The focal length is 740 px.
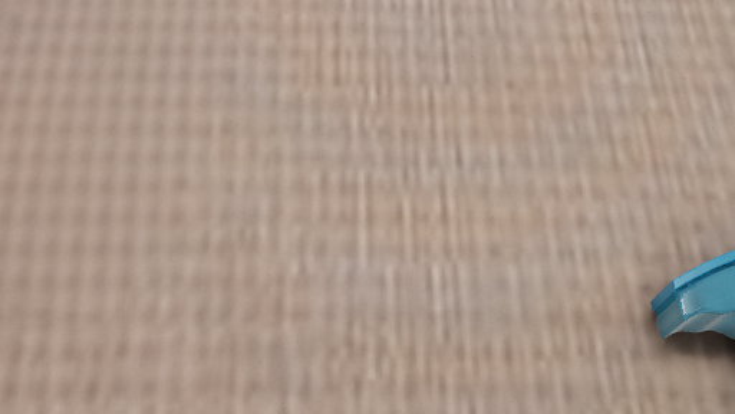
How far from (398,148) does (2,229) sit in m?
0.135

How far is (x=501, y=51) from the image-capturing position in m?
0.285

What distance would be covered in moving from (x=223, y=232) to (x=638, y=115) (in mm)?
156

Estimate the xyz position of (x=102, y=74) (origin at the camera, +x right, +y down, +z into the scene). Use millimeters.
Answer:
(-97, -49, 272)

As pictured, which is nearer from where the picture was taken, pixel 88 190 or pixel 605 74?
pixel 88 190

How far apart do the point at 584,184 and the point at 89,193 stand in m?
0.170

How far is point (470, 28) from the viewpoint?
289 mm

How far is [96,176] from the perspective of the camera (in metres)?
0.254

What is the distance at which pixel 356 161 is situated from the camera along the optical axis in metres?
0.261

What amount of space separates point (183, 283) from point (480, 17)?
152 millimetres

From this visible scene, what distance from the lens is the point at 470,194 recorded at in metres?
0.257

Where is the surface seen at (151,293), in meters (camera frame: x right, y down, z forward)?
(-0.069, 0.028, 0.236)

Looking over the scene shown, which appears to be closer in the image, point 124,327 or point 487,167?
point 124,327

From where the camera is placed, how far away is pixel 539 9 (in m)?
0.295

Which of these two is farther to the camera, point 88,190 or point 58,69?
point 58,69

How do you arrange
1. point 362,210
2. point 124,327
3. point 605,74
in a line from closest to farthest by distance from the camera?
1. point 124,327
2. point 362,210
3. point 605,74

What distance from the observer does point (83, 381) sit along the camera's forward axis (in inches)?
8.80

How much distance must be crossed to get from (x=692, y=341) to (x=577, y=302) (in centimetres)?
3.8

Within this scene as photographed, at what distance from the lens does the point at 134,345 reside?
22.9 cm

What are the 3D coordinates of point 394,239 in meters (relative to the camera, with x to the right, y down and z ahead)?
(0.009, 0.011, 0.249)

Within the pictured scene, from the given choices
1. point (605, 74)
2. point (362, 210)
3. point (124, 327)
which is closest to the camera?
point (124, 327)

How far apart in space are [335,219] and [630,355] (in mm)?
104

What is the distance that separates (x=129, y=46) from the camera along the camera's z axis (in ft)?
0.912
